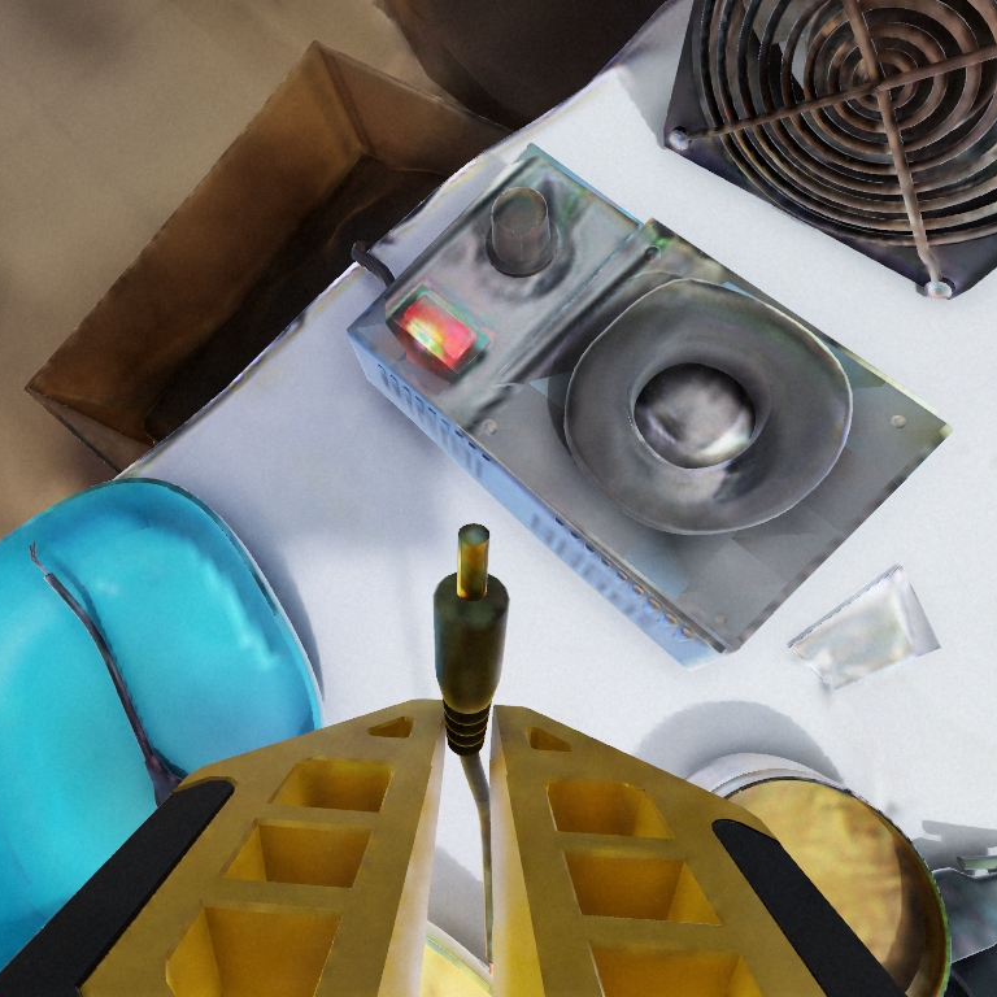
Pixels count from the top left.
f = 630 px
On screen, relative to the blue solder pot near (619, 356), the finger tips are lower.
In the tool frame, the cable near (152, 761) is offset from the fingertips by 4 in left, 4 in down and 3 in forward.
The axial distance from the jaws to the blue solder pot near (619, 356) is 4 in.
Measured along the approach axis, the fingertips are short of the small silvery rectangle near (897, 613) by 4 in.
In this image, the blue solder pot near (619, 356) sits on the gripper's right.
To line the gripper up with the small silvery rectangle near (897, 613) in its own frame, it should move 5 in right and 2 in down.
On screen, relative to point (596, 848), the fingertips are higher.
